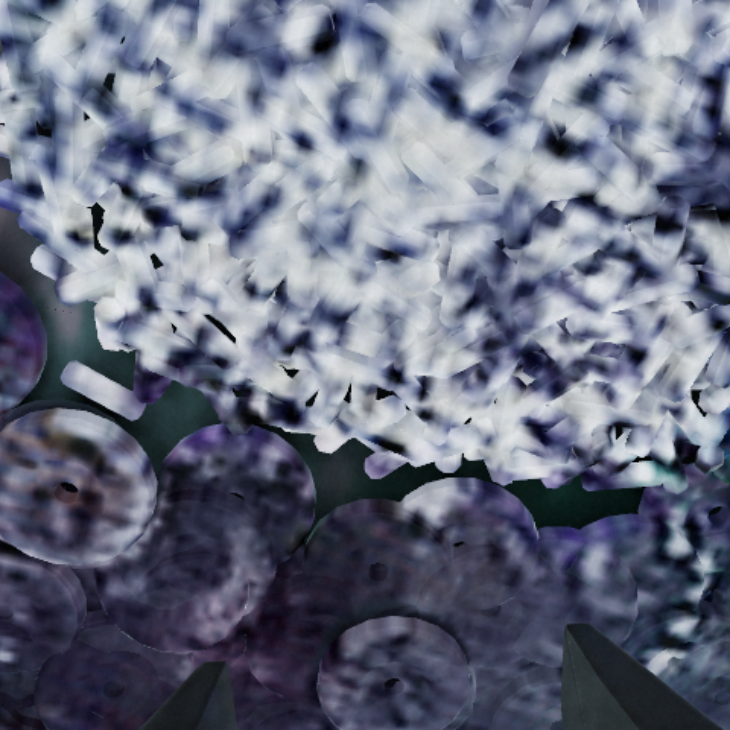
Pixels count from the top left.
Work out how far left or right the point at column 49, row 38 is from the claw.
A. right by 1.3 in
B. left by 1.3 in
B

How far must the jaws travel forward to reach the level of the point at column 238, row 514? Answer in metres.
0.009 m

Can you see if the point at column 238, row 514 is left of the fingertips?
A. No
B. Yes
B

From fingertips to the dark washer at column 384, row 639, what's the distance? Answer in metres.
0.006 m

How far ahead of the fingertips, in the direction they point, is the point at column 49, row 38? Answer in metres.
0.009 m

